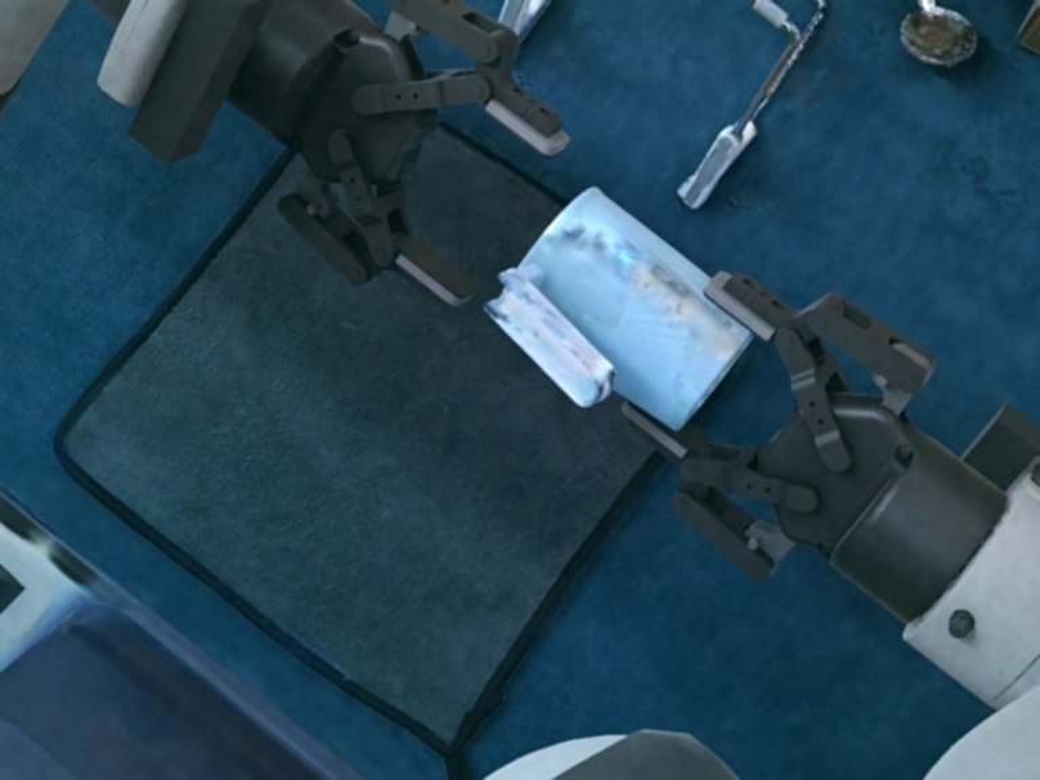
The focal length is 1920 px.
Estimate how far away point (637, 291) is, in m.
0.870
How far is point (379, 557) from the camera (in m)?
1.086
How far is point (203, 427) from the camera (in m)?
1.101
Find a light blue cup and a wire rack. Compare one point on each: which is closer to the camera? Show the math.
Light blue cup: pixel (680, 347), depth ≈ 86.8 cm
Wire rack: pixel (741, 130), depth ≈ 106.6 cm
Compare the depths: 86.8 < 106.6
Closer to the camera: light blue cup
